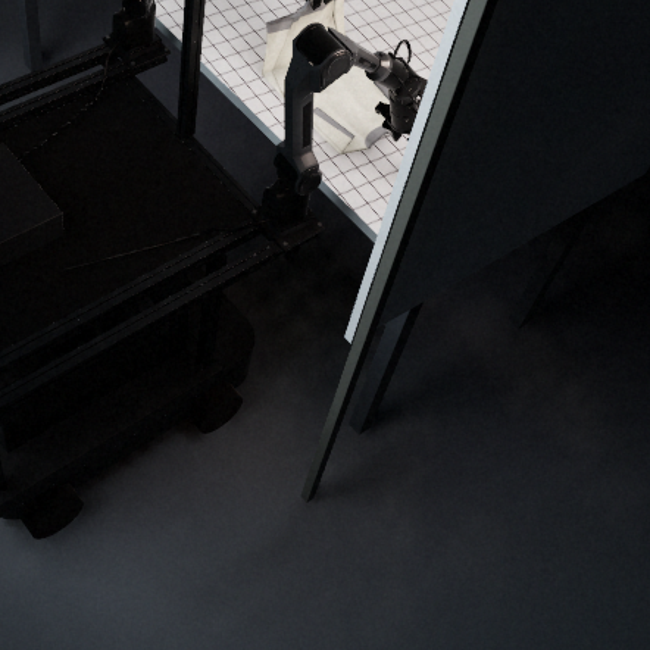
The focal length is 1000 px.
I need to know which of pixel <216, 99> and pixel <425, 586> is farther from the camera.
Pixel <216, 99> is further.
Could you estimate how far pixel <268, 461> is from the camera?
I'd say 8.6 ft.
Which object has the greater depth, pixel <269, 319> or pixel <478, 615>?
Looks like pixel <269, 319>.
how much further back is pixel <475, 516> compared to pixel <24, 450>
My estimate is 1.2 ft.
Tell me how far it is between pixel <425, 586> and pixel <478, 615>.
0.5 ft or so.
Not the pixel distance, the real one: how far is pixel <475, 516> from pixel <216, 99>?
Best guess: 5.4 ft.
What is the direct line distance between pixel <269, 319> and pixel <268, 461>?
Close to 1.5 ft.
